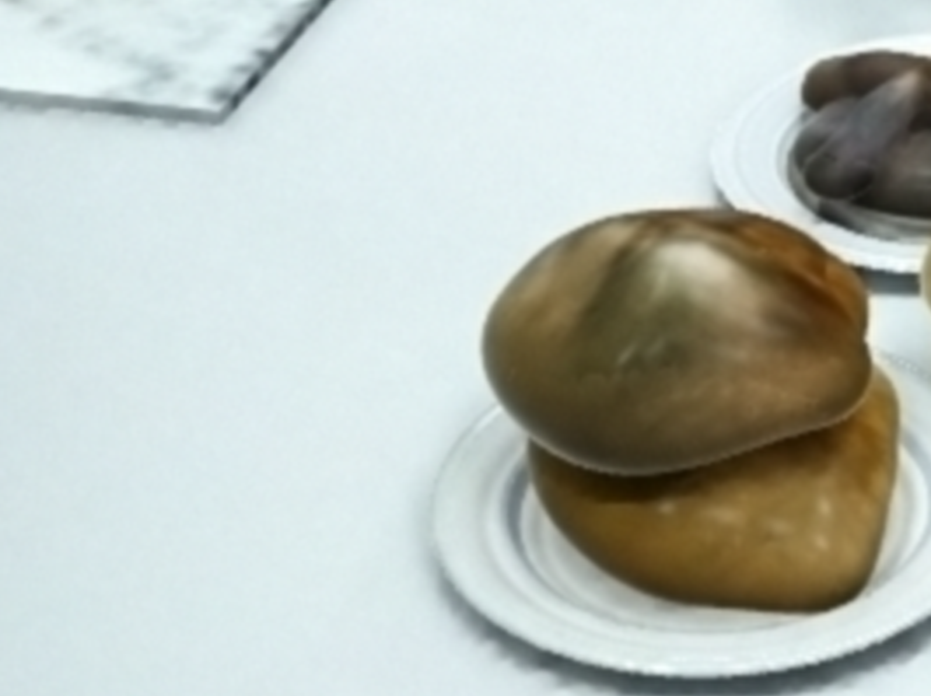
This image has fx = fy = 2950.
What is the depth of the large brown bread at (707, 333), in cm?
93.8
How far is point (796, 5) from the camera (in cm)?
129.1
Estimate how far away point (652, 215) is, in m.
0.951
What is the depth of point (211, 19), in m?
1.280
